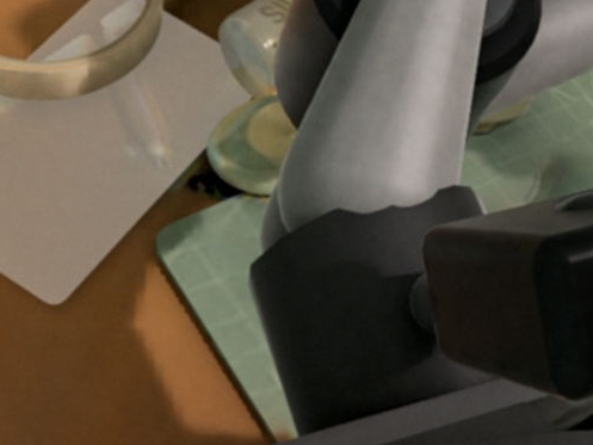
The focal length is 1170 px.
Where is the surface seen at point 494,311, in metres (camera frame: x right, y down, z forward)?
(0.028, 0.013, 0.165)

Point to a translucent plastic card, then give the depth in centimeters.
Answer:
(76,168), 39.9 centimeters

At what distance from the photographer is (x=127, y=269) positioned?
38.3cm

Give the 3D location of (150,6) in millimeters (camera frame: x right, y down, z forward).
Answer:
(-52, -78, 426)

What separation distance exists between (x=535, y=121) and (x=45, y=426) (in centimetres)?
20.8

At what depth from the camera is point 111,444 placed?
0.35 m

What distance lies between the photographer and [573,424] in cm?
28.3

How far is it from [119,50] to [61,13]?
0.04m

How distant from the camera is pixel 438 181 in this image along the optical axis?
0.811 ft

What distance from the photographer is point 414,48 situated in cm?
24.8

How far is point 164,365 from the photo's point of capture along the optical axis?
36.4cm

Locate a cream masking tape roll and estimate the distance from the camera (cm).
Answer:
(6, 73), 40.2 cm

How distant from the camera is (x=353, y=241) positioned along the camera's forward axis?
0.24 m

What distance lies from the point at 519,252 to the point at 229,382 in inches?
8.59

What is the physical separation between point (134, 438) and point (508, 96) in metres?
0.15

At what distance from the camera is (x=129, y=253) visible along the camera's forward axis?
1.267ft
